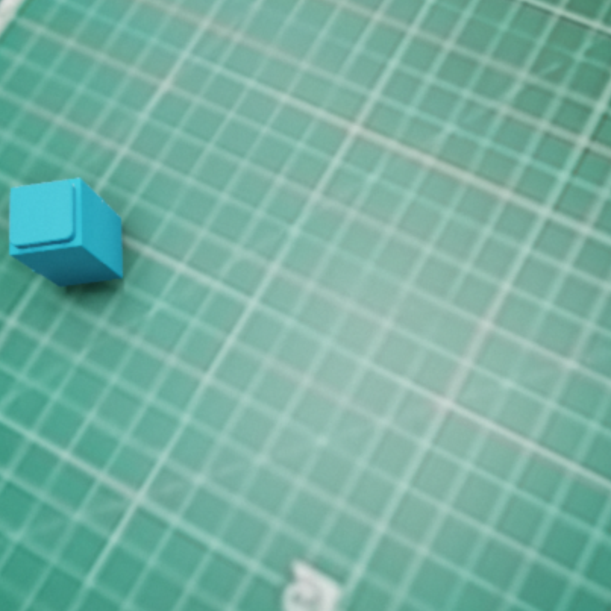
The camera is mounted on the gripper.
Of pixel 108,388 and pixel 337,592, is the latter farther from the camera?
No

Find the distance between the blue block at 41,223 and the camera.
0.147 m

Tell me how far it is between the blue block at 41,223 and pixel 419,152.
0.085 m

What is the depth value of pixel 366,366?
0.148 m

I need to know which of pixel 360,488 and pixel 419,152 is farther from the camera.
Pixel 419,152

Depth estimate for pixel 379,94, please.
0.168 m

